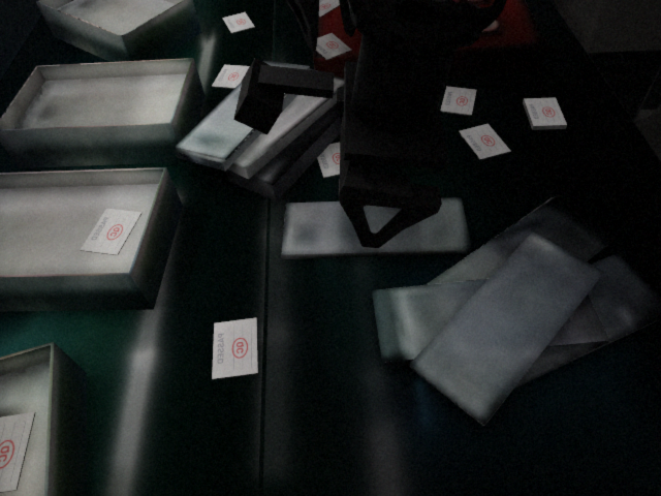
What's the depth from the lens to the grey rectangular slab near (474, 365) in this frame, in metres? 0.332 m
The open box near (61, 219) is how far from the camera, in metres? 0.421 m
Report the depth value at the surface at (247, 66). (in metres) 0.605 m
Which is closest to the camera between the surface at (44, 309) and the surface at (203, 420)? The surface at (203, 420)
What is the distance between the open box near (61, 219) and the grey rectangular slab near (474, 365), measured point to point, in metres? 0.353 m
